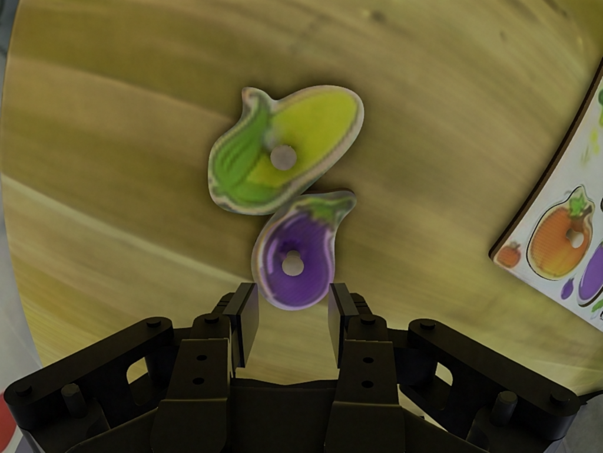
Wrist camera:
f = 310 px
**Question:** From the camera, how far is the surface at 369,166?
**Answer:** The distance from the camera to the surface at 369,166 is 14.1 centimetres.

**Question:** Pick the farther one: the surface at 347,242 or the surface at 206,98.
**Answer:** In this photo, of the surface at 347,242 and the surface at 206,98, the more distant one is the surface at 347,242.

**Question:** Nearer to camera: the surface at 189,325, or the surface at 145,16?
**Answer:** In the depth comparison of the surface at 189,325 and the surface at 145,16, the closer one is the surface at 145,16.

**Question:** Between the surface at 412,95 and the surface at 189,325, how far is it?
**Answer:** Measured in 3D, the distance from the surface at 189,325 to the surface at 412,95 is 19.1 centimetres.

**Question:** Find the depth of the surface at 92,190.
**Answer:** The distance from the camera to the surface at 92,190 comes out to 14.7 centimetres.

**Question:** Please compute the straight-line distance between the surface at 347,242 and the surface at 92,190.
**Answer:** The surface at 347,242 and the surface at 92,190 are 14.6 centimetres apart.

